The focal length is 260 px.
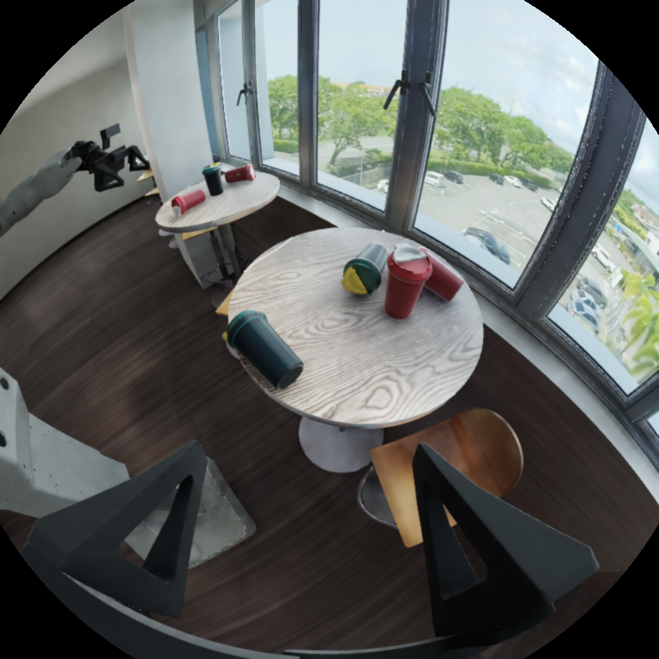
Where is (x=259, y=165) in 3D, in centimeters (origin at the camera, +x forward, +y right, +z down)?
(136.7, -43.1, -101.2)

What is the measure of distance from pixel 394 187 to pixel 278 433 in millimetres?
1350

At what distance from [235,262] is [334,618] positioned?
1.978 meters

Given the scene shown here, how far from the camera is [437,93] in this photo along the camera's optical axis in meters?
0.485

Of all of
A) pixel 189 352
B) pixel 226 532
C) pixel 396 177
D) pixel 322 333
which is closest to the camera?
pixel 322 333

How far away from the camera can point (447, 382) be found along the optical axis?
454 mm

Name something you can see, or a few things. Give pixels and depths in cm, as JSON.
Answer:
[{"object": "dark cup", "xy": [216, 188], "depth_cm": 97.5}, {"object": "red cup", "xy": [410, 275], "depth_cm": 43.7}]

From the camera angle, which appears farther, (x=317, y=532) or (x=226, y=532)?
(x=317, y=532)

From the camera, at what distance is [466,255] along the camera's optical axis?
3.482 feet

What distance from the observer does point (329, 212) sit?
41.46 inches

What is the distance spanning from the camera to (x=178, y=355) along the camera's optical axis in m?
1.724

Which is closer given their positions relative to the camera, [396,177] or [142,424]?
[396,177]

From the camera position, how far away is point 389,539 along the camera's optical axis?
3.392ft

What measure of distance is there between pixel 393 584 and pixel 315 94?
7.528 ft

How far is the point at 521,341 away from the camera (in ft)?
2.087

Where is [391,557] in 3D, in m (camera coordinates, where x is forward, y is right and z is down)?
(0.968, 0.319, 1.167)

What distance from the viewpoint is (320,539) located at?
1044 millimetres

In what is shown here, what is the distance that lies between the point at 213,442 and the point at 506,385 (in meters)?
1.497
